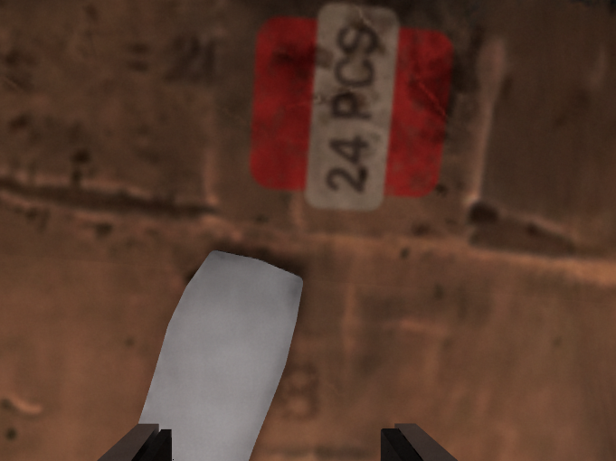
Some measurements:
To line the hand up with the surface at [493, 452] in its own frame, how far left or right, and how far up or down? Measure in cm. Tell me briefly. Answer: It's 5.9 cm to the right and 1.3 cm down.
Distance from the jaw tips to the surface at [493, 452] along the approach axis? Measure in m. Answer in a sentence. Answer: In the pointing direction, the distance still to close between the jaws and the surface at [493, 452] is 0.046 m.
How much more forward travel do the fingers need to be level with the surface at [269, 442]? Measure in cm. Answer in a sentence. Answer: The approach depth from the fingertips to the surface at [269, 442] is about 4.2 cm.
